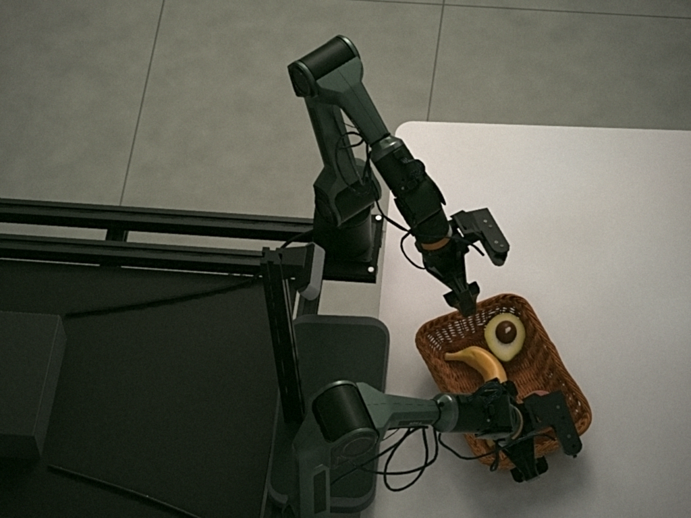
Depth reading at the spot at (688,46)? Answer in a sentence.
Judging by eye, the spot at (688,46) is 567 cm from the camera.

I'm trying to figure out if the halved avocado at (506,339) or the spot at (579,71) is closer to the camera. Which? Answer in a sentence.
Between the halved avocado at (506,339) and the spot at (579,71), the one closer to the camera is the halved avocado at (506,339).

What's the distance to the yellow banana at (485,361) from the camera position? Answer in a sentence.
Relative to the camera, the yellow banana at (485,361) sits at a depth of 430 cm.

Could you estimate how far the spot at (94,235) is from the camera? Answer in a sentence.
The camera sees the spot at (94,235) at a depth of 549 cm.

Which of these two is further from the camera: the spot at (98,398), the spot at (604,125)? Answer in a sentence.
Of the spot at (98,398) and the spot at (604,125), the more distant from the viewpoint is the spot at (604,125).

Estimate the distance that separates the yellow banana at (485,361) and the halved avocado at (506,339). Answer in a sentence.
The estimated distance from the halved avocado at (506,339) to the yellow banana at (485,361) is 5 cm.

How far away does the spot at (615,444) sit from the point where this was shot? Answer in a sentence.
The depth at the spot at (615,444) is 426 cm.

